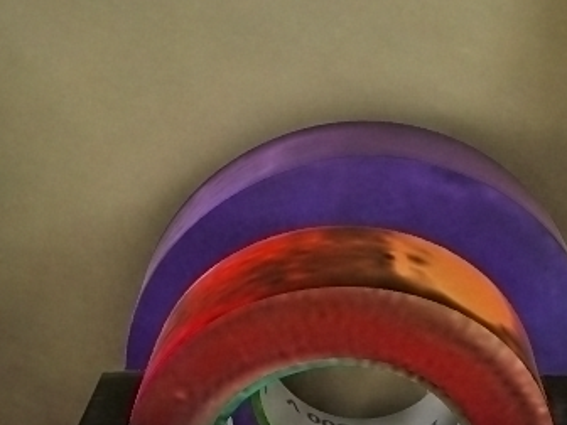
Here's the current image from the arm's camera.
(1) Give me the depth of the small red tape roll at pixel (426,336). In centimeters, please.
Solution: 11.4 cm.
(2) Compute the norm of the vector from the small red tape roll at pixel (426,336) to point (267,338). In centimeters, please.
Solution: That's roughly 1.7 cm.
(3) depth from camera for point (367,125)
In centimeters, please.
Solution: That's 16.3 cm.
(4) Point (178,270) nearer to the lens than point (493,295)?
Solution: no
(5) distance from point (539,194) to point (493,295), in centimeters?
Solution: I'd say 4.9 cm.
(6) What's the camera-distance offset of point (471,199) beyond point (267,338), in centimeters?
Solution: About 3.6 cm further away.
